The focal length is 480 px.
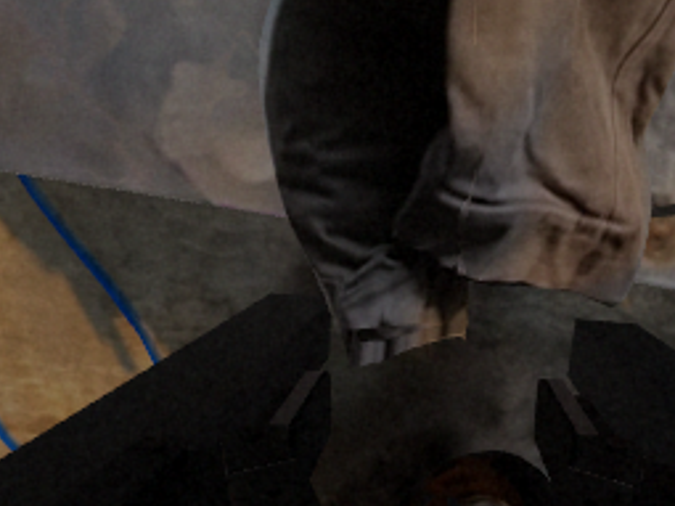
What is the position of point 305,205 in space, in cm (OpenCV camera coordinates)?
(-0.9, -1.7, 18.5)

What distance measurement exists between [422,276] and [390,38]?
0.331 feet

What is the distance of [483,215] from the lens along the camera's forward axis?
5.81 inches

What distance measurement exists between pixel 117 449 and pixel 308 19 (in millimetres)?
474

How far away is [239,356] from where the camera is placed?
2.410ft

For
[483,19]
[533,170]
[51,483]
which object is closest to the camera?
[483,19]

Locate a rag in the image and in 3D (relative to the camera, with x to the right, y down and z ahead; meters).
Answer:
(419, 149), at (0.025, -0.029, 0.136)

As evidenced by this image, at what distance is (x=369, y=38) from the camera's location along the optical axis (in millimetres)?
118

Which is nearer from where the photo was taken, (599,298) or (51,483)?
(599,298)

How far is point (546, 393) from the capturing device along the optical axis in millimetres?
126

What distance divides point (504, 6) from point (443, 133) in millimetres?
33

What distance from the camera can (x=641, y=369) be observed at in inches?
27.11

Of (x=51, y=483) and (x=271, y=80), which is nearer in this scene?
(x=271, y=80)

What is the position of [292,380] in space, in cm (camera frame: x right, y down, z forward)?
(-6.4, 22.3, 84.3)

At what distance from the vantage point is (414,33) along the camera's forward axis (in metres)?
0.11

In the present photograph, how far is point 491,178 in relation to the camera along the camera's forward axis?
14.3 centimetres

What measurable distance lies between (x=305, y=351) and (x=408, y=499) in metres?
0.46

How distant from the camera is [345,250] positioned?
0.18 metres
